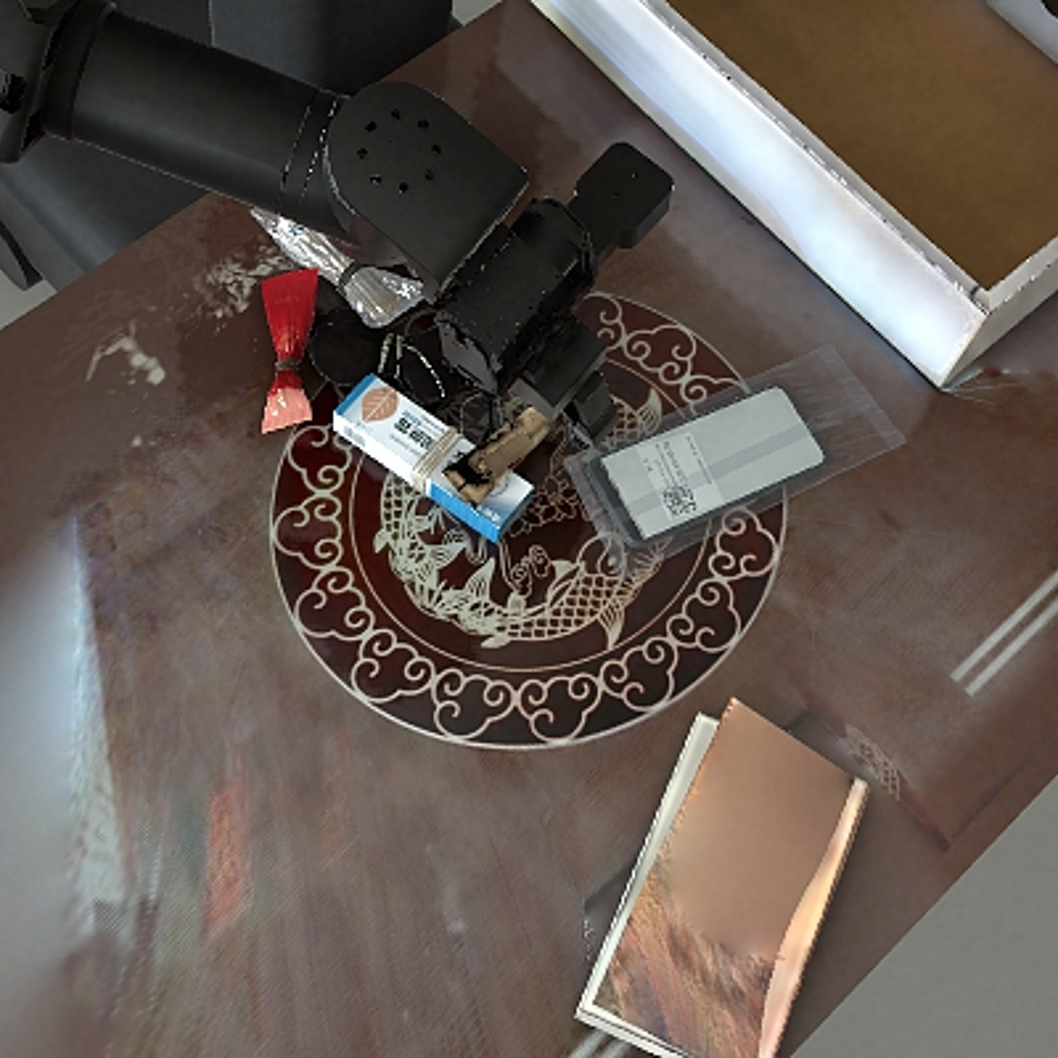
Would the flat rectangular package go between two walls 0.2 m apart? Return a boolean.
true
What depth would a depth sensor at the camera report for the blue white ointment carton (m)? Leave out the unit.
1.2
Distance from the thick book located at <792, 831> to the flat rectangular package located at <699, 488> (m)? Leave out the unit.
0.3
